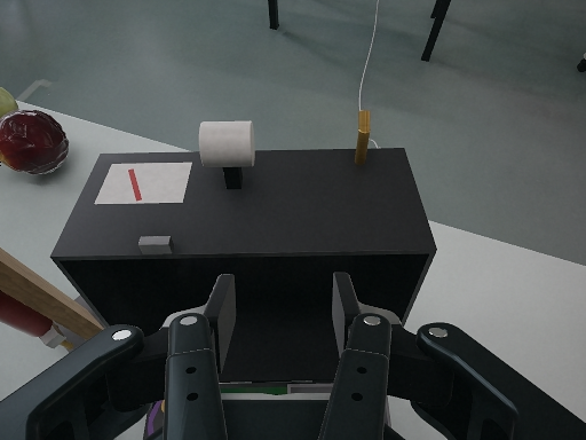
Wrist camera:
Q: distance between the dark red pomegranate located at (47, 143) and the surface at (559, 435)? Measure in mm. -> About 500 mm apart.
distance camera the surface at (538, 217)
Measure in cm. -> I'd say 129.9 cm.
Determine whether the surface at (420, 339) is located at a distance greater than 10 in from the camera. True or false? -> False.
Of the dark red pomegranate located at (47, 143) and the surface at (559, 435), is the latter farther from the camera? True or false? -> False.
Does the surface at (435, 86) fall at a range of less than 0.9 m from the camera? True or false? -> False.
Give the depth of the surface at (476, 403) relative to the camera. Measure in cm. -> Maybe 9.7 cm.
